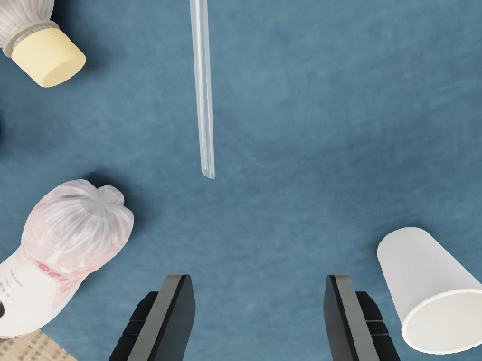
> What's the grasp width for the white paper cup in metres?
0.069
> Which is farther from the spot the photo was taken from, the clear straw or the white paper cup?
white paper cup
> Measure the straight-line distance from the white paper cup near <430, 316> to the clear straw near <201, 46>. Answer in metres.
0.288
